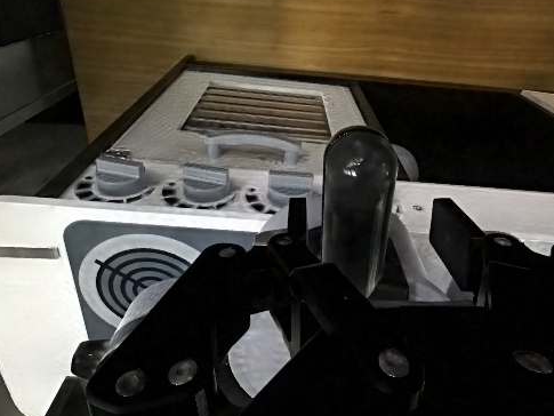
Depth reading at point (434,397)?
72 mm
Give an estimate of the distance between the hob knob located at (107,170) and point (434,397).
306 mm
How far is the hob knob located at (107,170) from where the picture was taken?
318 mm
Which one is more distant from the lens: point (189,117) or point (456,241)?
point (189,117)
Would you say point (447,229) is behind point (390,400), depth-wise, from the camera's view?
yes
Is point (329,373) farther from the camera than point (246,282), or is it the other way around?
point (246,282)
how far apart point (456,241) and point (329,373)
85 mm
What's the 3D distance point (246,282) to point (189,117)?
406 mm
